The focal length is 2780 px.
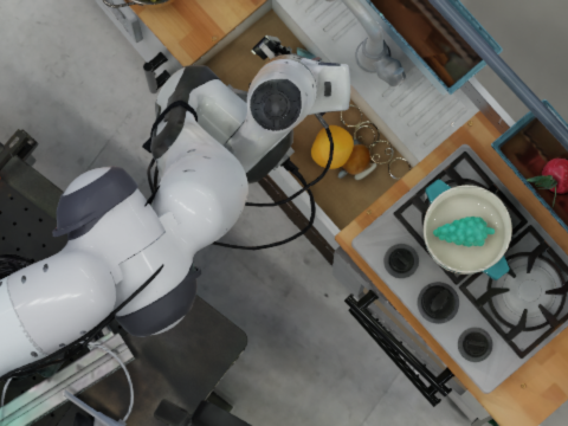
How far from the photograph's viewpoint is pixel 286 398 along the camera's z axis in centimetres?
452.5

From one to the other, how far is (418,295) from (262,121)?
41.4cm

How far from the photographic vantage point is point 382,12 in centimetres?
387.1

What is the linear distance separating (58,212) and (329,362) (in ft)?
3.93

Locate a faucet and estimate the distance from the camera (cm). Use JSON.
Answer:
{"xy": [378, 66], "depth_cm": 395.6}

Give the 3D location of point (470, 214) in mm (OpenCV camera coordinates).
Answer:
(265, 3, 3944)

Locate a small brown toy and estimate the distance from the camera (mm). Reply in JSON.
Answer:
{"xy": [360, 165], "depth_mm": 4049}

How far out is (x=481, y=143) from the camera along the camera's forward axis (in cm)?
399.6

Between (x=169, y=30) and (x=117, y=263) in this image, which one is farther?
(x=169, y=30)

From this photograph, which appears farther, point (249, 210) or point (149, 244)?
point (249, 210)

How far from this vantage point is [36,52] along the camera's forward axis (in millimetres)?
4593

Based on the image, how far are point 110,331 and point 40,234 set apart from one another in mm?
174

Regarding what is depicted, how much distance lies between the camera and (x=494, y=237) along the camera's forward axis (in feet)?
12.93

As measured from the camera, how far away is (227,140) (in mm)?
3747

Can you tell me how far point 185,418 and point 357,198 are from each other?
480 millimetres

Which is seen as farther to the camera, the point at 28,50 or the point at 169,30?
the point at 28,50

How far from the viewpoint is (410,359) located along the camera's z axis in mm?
4018

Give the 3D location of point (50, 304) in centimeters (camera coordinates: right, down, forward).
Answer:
(-28.1, 11.0, 333.5)

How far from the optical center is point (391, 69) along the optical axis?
12.944 ft
